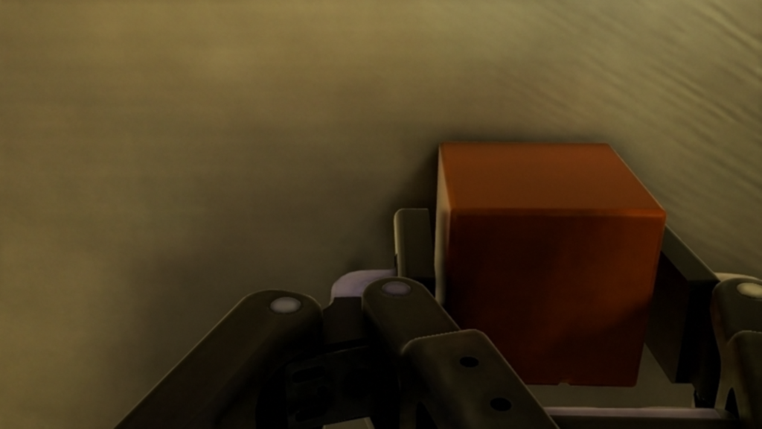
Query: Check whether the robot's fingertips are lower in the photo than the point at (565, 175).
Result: Yes.
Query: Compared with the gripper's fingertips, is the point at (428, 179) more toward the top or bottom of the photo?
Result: Top.
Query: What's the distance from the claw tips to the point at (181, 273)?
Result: 85 mm.
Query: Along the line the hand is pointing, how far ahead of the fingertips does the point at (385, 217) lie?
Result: 6 mm.
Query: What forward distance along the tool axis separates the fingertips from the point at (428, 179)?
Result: 5 mm.
